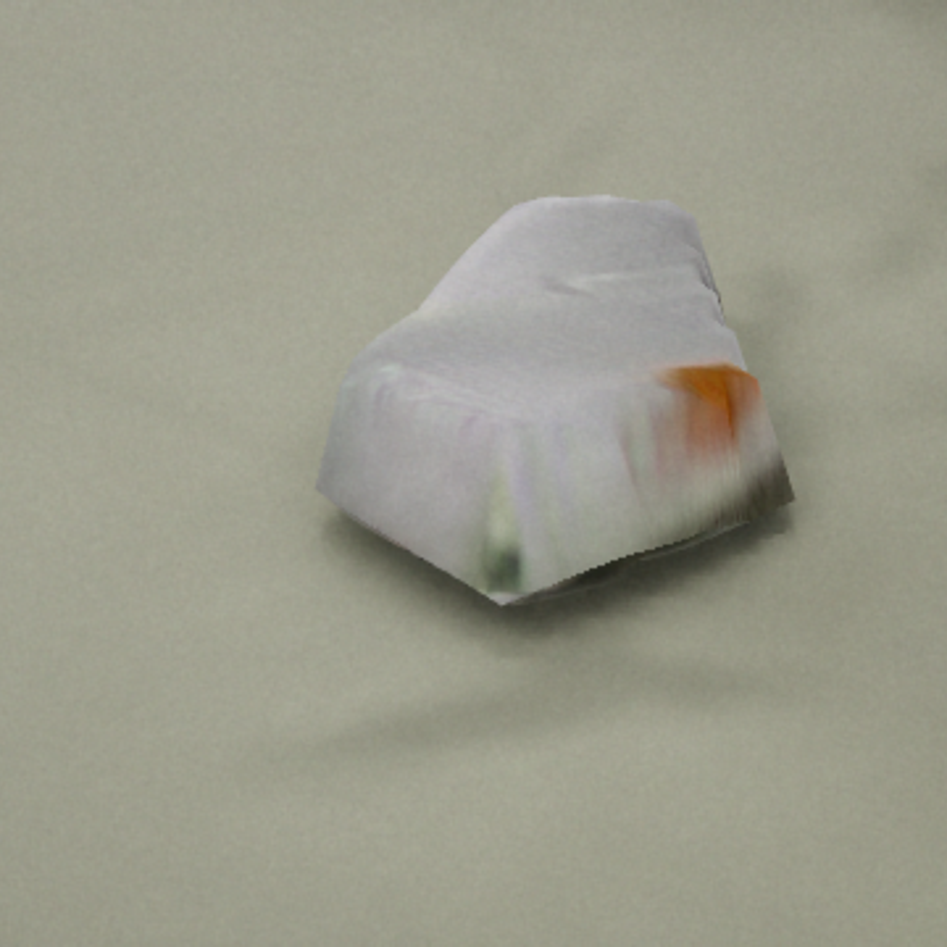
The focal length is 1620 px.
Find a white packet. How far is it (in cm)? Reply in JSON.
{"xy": [603, 456], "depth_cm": 19.8}
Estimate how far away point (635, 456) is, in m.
0.203
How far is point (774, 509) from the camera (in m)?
0.215
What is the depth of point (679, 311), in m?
0.229
